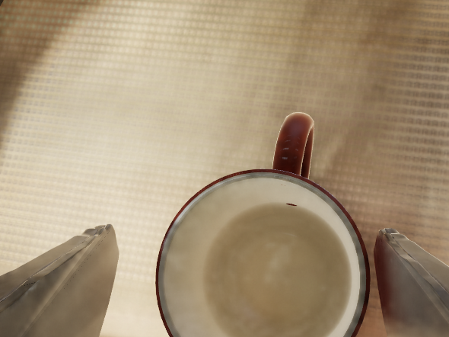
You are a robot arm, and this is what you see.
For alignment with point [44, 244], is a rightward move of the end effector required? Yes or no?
no
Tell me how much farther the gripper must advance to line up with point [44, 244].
3.5 centimeters
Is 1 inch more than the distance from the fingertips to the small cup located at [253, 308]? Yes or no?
no
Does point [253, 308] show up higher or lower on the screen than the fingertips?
lower
